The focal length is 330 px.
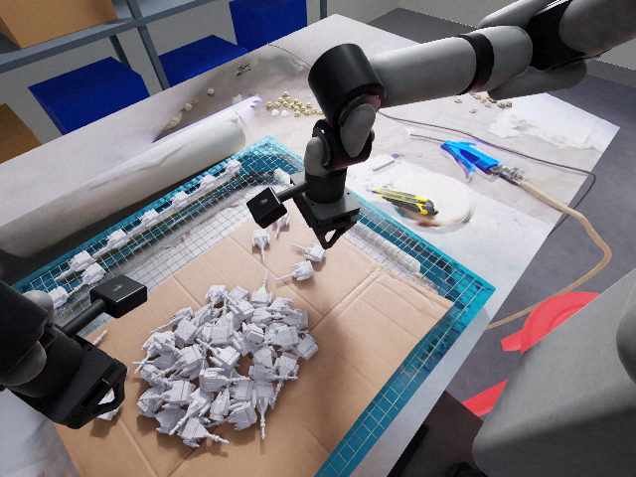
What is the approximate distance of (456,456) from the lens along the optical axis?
0.916 m

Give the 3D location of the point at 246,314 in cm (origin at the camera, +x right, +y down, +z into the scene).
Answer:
(-10.8, 11.5, 50.5)

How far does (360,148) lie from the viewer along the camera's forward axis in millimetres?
360

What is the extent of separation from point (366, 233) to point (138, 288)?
1.334 ft

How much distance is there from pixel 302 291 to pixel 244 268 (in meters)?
0.114

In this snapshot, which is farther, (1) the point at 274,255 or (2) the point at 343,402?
(1) the point at 274,255

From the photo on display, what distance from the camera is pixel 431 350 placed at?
502 millimetres

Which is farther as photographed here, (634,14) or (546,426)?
(634,14)

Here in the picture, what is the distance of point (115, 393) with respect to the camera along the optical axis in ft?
1.255

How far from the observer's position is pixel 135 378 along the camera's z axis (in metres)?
0.482

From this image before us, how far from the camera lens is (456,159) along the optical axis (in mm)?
843

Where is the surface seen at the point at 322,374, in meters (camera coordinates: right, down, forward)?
(0.006, 0.194, 0.477)

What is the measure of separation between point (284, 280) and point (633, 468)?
0.458 meters

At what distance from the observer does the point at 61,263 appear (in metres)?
0.619

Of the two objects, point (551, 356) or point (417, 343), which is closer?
point (551, 356)

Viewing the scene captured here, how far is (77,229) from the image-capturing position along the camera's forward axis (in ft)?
2.112

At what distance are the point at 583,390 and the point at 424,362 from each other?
0.290m
